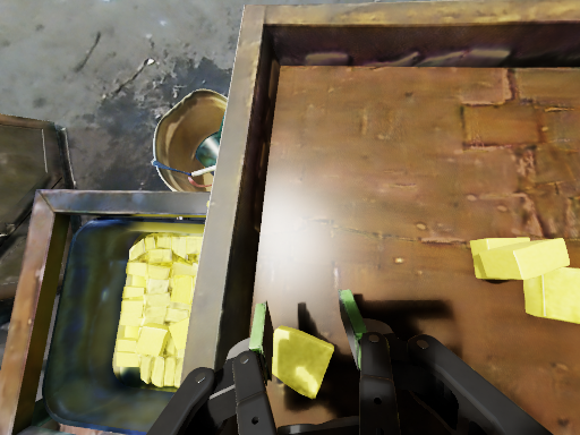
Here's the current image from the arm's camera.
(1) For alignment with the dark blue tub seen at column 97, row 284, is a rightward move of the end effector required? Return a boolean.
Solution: false
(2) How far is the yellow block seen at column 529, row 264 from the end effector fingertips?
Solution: 158 mm
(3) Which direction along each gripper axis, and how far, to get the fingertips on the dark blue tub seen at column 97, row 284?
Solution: 300 mm left, 102 mm down, 193 mm forward
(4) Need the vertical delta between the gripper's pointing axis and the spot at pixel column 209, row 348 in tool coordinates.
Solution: 46 mm down
